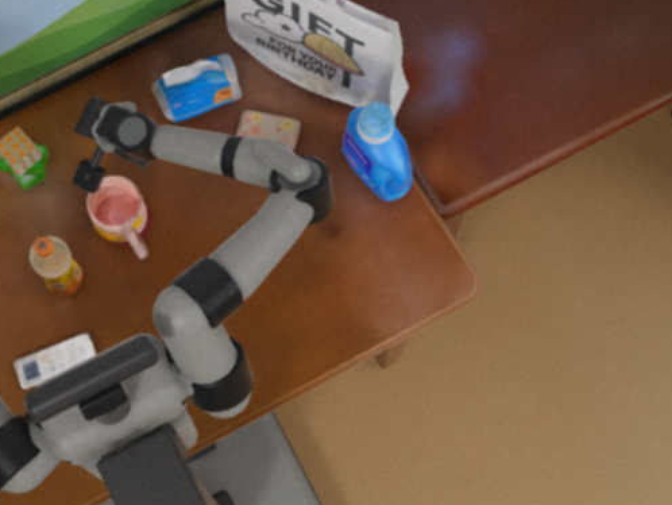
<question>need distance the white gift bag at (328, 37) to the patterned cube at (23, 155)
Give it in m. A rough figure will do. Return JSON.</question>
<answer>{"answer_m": 0.6}</answer>
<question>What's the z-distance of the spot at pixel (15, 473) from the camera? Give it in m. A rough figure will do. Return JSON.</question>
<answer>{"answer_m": 1.9}</answer>
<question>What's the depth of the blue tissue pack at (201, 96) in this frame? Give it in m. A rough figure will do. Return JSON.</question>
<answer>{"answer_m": 2.5}</answer>
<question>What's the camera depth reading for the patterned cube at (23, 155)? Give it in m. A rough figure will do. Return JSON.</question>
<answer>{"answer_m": 2.4}</answer>
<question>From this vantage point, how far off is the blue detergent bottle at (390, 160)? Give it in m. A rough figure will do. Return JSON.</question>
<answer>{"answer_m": 2.4}</answer>
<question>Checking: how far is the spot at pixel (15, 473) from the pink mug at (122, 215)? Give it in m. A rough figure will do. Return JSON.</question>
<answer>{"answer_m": 0.7}</answer>
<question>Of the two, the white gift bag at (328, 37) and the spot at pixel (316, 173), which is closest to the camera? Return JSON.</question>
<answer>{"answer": "spot at pixel (316, 173)"}</answer>
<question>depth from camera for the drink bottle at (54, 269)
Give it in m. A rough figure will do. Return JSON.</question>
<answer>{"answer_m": 2.3}</answer>
